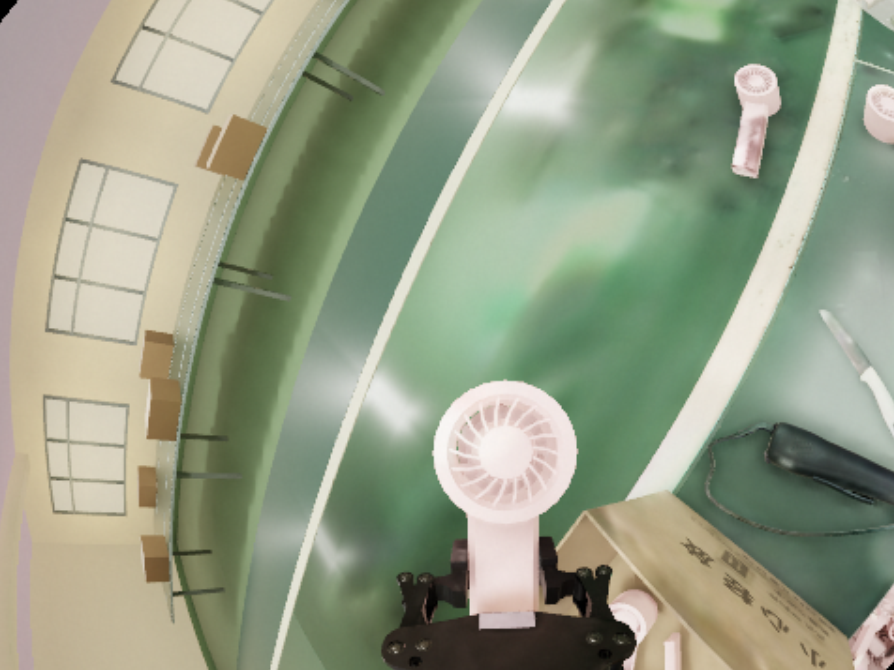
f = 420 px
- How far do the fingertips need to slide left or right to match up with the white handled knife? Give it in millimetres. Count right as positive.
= 398
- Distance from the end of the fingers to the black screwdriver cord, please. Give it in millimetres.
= 343
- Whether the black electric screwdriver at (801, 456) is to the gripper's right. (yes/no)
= Yes.
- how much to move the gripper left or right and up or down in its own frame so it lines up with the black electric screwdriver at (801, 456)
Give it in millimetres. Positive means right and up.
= 308, -32
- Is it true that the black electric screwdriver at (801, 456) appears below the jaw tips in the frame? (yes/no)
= No.
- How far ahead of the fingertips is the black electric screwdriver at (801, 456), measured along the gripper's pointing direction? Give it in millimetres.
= 139
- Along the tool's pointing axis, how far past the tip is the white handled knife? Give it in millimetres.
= 148
